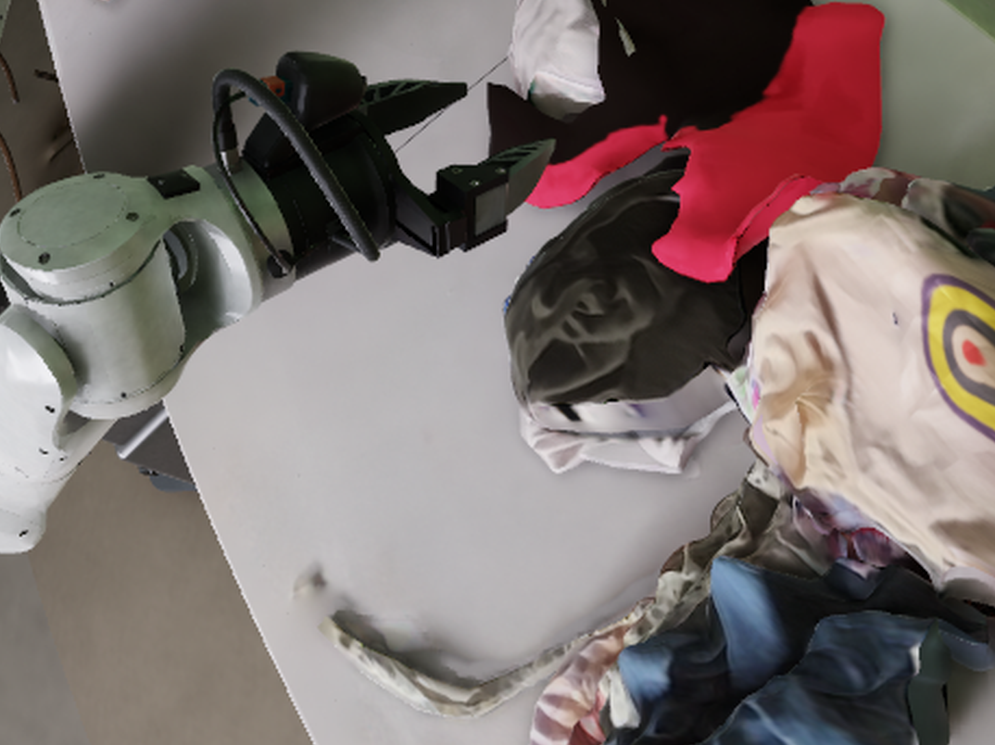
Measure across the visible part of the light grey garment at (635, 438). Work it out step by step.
True size ~ 12.5 cm
Edge pixels: (528, 442), (703, 436)
Apparent size = sqrt((703 - 528)**2 + (442 - 436)**2) = 175 px
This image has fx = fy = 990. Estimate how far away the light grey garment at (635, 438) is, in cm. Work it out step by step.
Distance from the camera = focal length * true size / apparent size = 990 * 12.5 / 175 = 70.7 cm
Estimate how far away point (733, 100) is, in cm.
71.1
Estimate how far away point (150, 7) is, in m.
1.084
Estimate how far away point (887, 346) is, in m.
0.469
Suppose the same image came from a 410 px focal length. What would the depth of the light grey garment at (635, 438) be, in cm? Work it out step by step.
Distance from the camera = focal length * true size / apparent size = 410 * 12.5 / 175 = 29.3 cm
